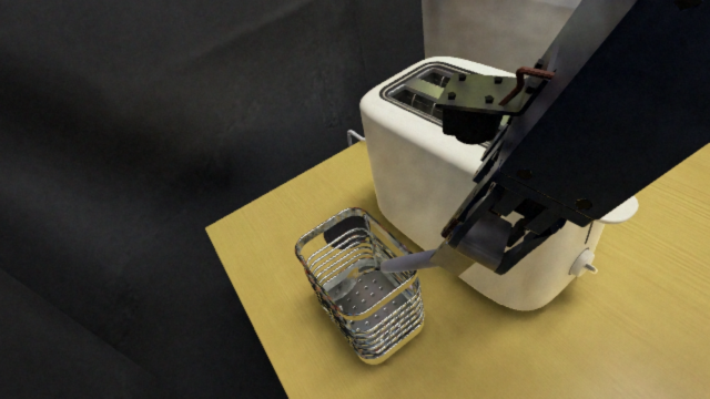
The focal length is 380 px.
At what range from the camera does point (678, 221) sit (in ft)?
1.32

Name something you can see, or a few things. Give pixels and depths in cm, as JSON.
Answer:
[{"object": "utensil", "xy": [395, 266], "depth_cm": 30.0}, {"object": "wire cutlery holder", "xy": [392, 306], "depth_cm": 38.3}]

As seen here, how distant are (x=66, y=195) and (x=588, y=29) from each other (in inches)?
22.62

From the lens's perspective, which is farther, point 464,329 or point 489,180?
point 464,329

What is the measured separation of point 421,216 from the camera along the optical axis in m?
0.38

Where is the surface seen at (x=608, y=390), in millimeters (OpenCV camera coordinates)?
(204, 154, 307)

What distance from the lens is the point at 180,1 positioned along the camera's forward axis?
0.43 meters

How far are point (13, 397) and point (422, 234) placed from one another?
441 millimetres

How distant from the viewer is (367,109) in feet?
1.20

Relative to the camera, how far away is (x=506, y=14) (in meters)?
0.39

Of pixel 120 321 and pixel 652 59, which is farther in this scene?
pixel 120 321

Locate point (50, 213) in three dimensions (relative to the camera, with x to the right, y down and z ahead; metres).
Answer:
(-0.385, 0.018, 0.484)

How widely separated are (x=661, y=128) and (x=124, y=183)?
57.5 centimetres

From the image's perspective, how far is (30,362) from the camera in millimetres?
409

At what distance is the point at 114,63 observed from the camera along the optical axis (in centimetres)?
40.3

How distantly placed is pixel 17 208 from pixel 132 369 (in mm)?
296

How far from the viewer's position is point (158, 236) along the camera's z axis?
59.4 centimetres

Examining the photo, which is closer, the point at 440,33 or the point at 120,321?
the point at 440,33
